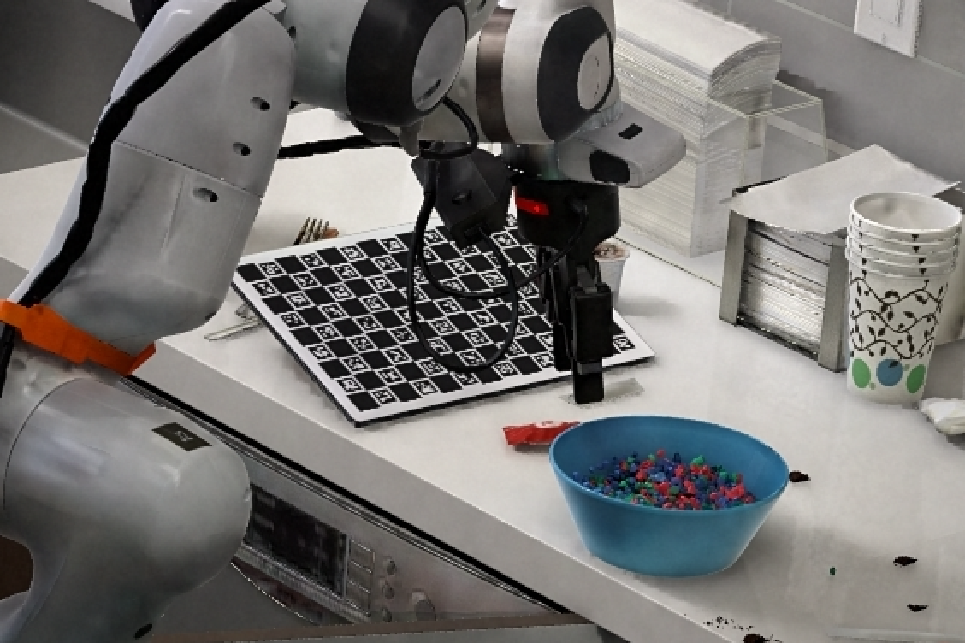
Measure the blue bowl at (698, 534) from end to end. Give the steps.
Physical span ~ 15.6 cm
Edges: (563, 496), (779, 496)
Span in the image = 779 - 563 = 216 px
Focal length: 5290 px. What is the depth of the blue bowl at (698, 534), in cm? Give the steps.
Depth = focal length * physical span / span in the image = 5290 * 15.6 / 216 = 382.1 cm
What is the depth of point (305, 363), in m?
4.046
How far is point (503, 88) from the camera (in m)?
3.628
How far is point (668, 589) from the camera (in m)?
3.795
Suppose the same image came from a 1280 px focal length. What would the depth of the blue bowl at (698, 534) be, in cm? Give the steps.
Depth = focal length * physical span / span in the image = 1280 * 15.6 / 216 = 92.4 cm
